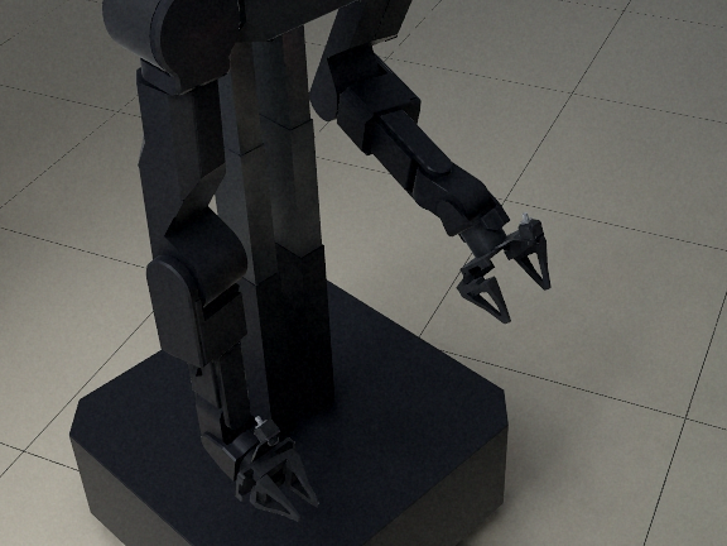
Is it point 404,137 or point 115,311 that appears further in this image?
point 115,311

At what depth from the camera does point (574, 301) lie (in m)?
2.610

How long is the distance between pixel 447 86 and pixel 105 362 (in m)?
1.438

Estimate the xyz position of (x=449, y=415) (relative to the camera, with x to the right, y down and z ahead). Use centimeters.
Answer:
(15.3, 25.1, 200.5)

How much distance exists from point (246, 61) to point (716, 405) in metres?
1.315

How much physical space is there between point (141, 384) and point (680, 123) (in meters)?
1.831

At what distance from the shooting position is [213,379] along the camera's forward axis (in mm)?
1614

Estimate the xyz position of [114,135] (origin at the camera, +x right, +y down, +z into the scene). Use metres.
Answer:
(-0.708, -0.389, 3.252)

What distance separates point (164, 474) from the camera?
192.1 cm

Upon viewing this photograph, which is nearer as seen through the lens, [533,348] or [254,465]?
[254,465]

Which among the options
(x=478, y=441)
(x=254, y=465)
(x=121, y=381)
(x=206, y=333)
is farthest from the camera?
(x=121, y=381)

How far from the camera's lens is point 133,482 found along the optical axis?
1911 mm

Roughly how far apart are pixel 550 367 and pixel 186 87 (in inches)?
53.18

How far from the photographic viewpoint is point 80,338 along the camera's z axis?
2571 mm

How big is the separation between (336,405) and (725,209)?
1.345 meters

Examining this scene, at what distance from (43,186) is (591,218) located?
1446 mm

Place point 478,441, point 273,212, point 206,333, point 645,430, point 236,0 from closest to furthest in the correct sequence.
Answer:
point 236,0, point 206,333, point 273,212, point 478,441, point 645,430

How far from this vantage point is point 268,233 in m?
1.720

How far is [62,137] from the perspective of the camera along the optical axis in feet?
10.681

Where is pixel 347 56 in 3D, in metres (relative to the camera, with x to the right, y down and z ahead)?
(-0.025, -0.340, 1.785)

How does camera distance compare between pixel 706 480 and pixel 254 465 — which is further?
pixel 706 480

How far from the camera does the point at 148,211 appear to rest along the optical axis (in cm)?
147.5

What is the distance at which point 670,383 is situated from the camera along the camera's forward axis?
2388 millimetres
